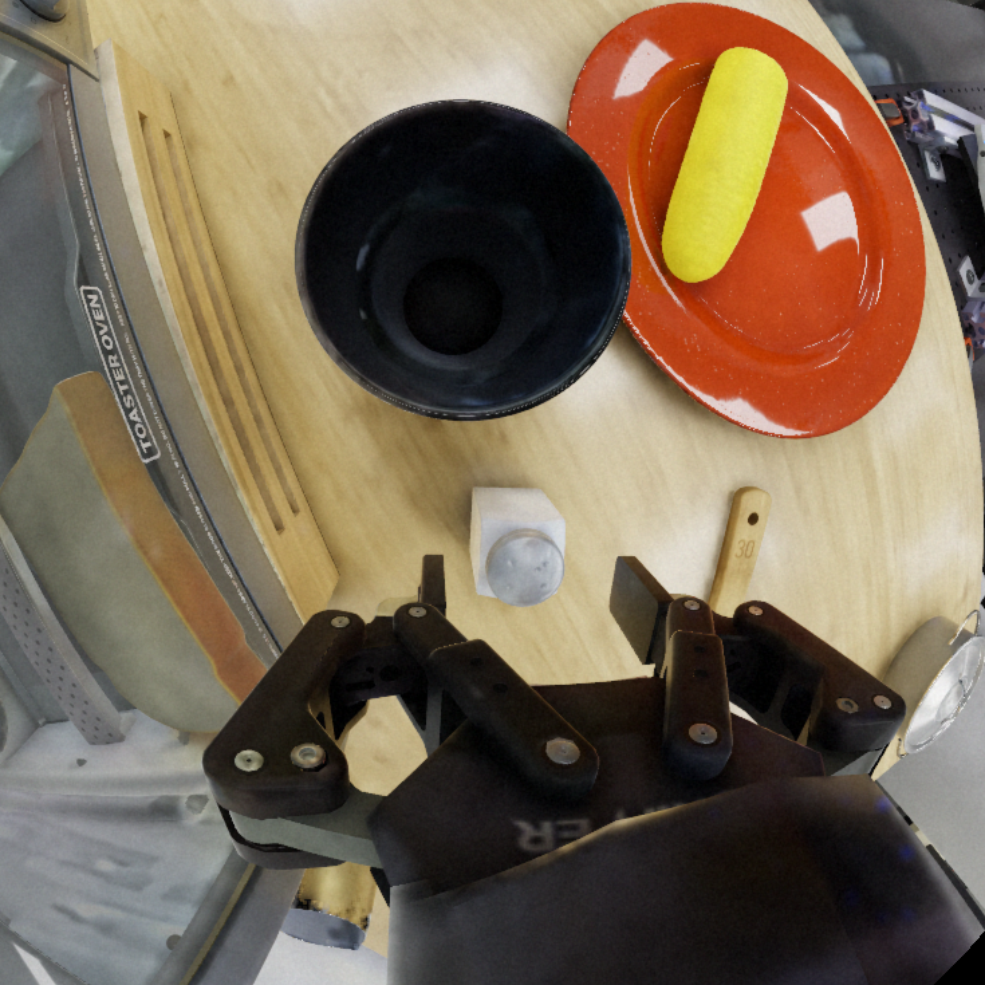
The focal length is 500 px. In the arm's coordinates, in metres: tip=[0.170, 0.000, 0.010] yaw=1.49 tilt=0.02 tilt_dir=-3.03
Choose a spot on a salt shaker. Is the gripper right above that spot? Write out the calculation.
Salt shaker: pixel (503, 554)
Going straight down, the gripper lands at: (521, 556)
Error right in the picture ≈ -0.007 m
Error up in the picture ≈ 0.000 m
Picture right, in the arm's axes = (cos(yaw), sin(yaw)) = (cos(1.49), sin(1.49)) = (0.081, 0.997)
Picture up, in the arm's axes = (-sin(yaw), cos(yaw)) = (-0.997, 0.081)
Move = error right × picture right + error up × picture up = -0.007 × (0.081, 0.997) + 0.000 × (-0.997, 0.081) = (-0.001, -0.007) m
Goal = tip + move = (0.170, 0.000) + (-0.001, -0.007) = (0.169, -0.007) m
Distance to move = √((-0.001)² + (-0.007)²) = 0.007 m
Lined up (within 0.02 m)? 0.007 < 0.02, so yes
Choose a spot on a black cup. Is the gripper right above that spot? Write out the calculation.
Black cup: pixel (488, 205)
Going straight down, the gripper lands at: (521, 556)
Error right in the picture ≈ -0.019 m
Error up in the picture ≈ 0.124 m
Picture right, in the arm's axes = (cos(yaw), sin(yaw)) = (cos(1.49), sin(1.49)) = (0.081, 0.997)
Picture up, in the arm's axes = (-sin(yaw), cos(yaw)) = (-0.997, 0.081)
Move = error right × picture right + error up × picture up = -0.019 × (0.081, 0.997) + 0.124 × (-0.997, 0.081) = (-0.125, -0.009) m
Goal = tip + move = (0.170, 0.000) + (-0.125, -0.009) = (0.045, -0.009) m
Distance to move = √((-0.125)² + (-0.009)²) = 0.125 m
Lined up (within 0.02 m)? 0.125 ≥ 0.02, so no
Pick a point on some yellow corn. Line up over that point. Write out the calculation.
Yellow corn: pixel (724, 168)
Going straight down, the gripper lands at: (521, 556)
Error right in the picture ≈ 0.094 m
Error up in the picture ≈ 0.171 m
Picture right, in the arm's axes = (cos(yaw), sin(yaw)) = (cos(1.49), sin(1.49)) = (0.081, 0.997)
Picture up, in the arm's axes = (-sin(yaw), cos(yaw)) = (-0.997, 0.081)
Move = error right × picture right + error up × picture up = 0.094 × (0.081, 0.997) + 0.171 × (-0.997, 0.081) = (-0.163, 0.108) m
Goal = tip + move = (0.170, 0.000) + (-0.163, 0.108) = (0.007, 0.108) m
Distance to move = √((-0.163)² + 0.108²) = 0.196 m
Lined up already (within 0.02 m)? 0.196 ≥ 0.02, so no
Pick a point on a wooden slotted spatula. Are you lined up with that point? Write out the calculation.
Wooden slotted spatula: pixel (721, 598)
Going straight down, the gripper lands at: (521, 556)
Error right in the picture ≈ 0.135 m
Error up in the picture ≈ -0.052 m
Picture right, in the arm's axes = (cos(yaw), sin(yaw)) = (cos(1.49), sin(1.49)) = (0.081, 0.997)
Picture up, in the arm's axes = (-sin(yaw), cos(yaw)) = (-0.997, 0.081)
Move = error right × picture right + error up × picture up = 0.135 × (0.081, 0.997) + (-0.052) × (-0.997, 0.081) = (0.063, 0.130) m
Goal = tip + move = (0.170, 0.000) + (0.063, 0.130) = (0.233, 0.130) m
Distance to move = √(0.063² + 0.130²) = 0.144 m
Lined up (within 0.02 m)? 0.144 ≥ 0.02, so no
